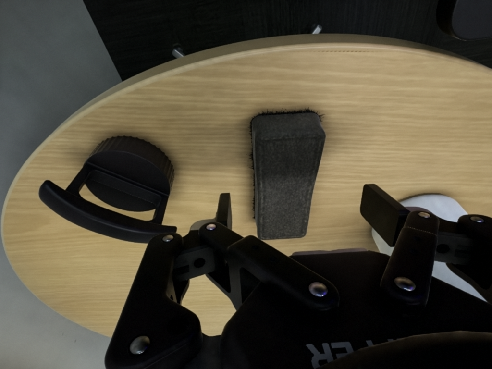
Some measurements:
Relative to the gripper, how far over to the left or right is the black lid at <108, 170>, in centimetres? left by 13.8
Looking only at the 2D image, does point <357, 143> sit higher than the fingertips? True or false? True
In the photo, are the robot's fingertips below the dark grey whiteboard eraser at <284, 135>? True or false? True
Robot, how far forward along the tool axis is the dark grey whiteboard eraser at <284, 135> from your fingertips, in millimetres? 13
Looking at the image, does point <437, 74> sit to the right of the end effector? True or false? True
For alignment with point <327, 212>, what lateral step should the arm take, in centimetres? right by 5.8
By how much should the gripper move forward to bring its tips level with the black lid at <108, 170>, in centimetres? 2.9
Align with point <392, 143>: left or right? right
